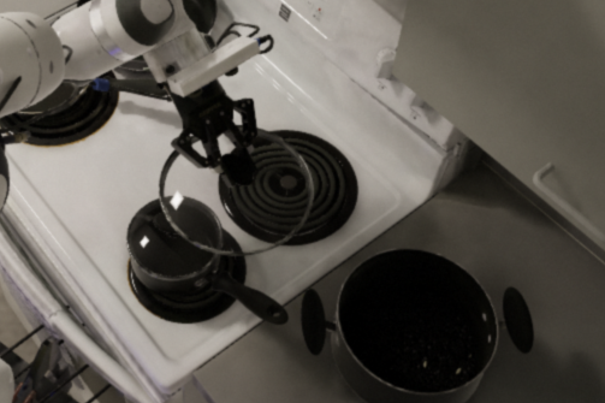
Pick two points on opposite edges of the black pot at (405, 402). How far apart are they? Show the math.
Real span ≈ 23.4 cm
Edge pixels: (365, 260), (472, 394)
Span in the image = sqrt((472 - 365)^2 + (394 - 260)^2) = 171 px
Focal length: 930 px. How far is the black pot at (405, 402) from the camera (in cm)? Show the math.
Distance = focal length * real span / span in the image = 930 * 23.4 / 171 = 127.3 cm
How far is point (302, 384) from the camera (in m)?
1.366
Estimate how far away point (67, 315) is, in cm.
152.0
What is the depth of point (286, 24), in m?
1.655
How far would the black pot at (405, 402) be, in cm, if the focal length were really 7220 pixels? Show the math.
Distance = focal length * real span / span in the image = 7220 * 23.4 / 171 = 988.0 cm
